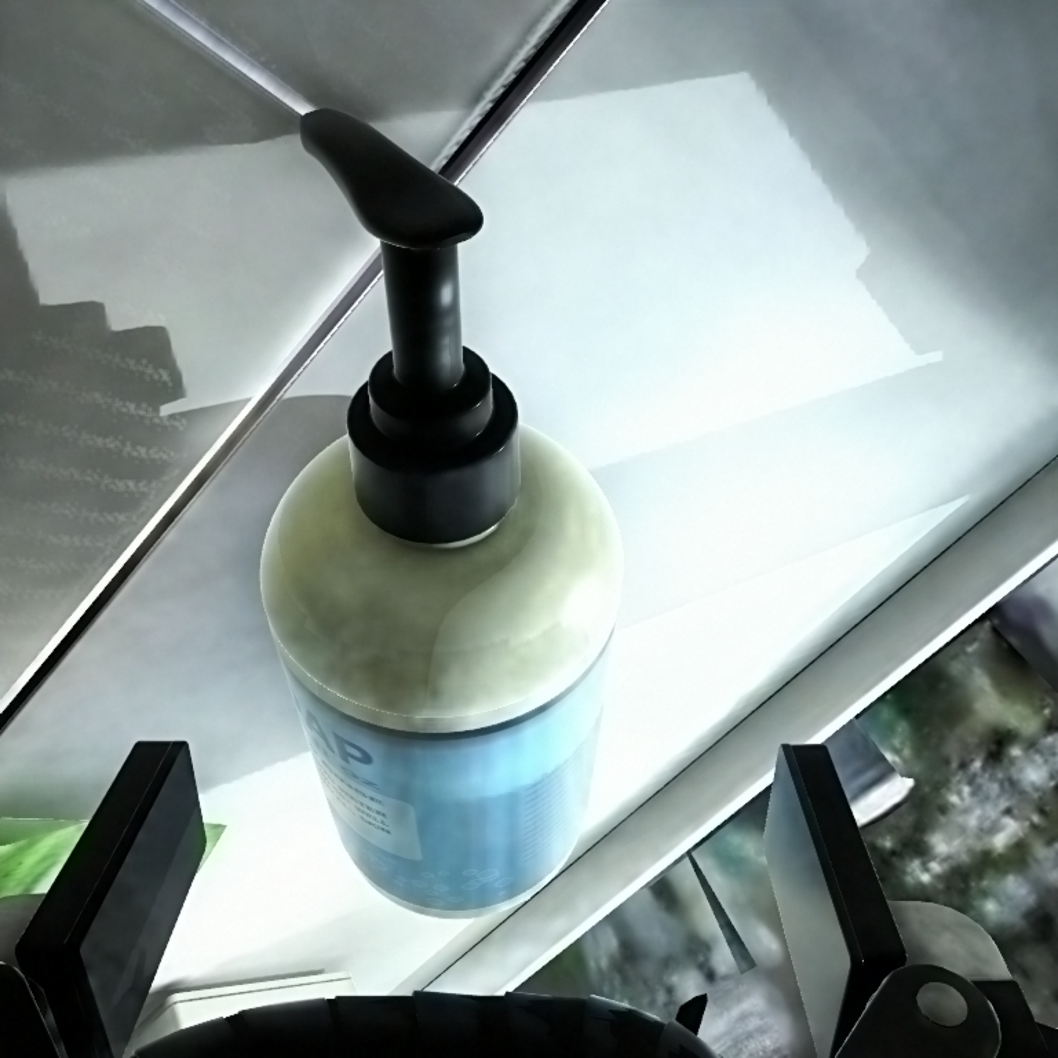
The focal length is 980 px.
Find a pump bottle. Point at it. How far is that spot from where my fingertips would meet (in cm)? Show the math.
Where the fingertips would meet: pixel (476, 737), depth: about 15.8 cm
Pump bottle: pixel (471, 692), depth: about 16.0 cm
Forward = object depth - fingertip depth = 16.0 - 15.8 = 0.2 cm
Right of the fingertips: about -0.1 cm
Down from the fingertips: about -0.7 cm
Distance = sqrt(forward^2 + right^2 + down^2) = sqrt(0.2^2 + (-0.1)^2 + (-0.7)^2) = 0.7 cm
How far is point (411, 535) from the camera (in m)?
0.16
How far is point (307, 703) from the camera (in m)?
0.18
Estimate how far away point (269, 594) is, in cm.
17.1
